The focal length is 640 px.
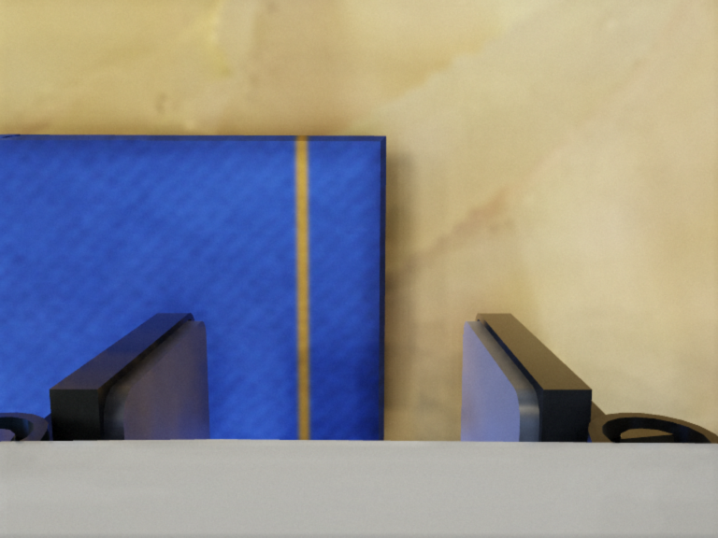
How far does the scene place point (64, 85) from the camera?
0.13m

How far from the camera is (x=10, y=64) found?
13.0 centimetres

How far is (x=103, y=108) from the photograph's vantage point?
131mm

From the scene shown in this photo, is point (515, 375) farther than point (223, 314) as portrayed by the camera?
No

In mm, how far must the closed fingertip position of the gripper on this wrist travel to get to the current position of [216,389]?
32

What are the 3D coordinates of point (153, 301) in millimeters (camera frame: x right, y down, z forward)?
(-40, 6, 127)

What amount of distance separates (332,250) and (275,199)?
0.58 inches

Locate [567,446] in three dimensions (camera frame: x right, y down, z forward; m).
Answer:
(0.011, 0.009, 0.033)

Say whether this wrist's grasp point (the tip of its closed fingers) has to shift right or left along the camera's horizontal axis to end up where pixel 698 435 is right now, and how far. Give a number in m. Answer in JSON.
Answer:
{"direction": "right", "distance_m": 0.037}

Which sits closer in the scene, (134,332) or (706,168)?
(134,332)

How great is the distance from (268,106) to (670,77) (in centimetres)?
8.2

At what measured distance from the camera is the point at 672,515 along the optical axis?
0.03 m

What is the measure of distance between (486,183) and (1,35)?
10.2 centimetres

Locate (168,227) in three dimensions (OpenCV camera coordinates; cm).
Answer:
(-3.7, -0.8, 12.5)

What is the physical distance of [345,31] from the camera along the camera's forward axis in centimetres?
12.9

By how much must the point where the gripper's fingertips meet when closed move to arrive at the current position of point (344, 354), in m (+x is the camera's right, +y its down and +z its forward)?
(0.001, -0.005, 0.019)

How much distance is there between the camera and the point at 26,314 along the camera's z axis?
127mm

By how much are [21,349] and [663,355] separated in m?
0.13

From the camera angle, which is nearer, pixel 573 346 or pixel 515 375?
pixel 515 375

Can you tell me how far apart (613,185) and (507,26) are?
0.128ft

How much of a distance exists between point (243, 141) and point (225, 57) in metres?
0.02

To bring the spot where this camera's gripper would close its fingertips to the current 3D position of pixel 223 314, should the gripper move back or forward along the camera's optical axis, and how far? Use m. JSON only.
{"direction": "forward", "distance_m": 0.018}

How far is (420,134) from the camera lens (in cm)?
13.2

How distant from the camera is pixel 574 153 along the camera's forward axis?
0.13 metres

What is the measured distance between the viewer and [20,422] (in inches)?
2.58
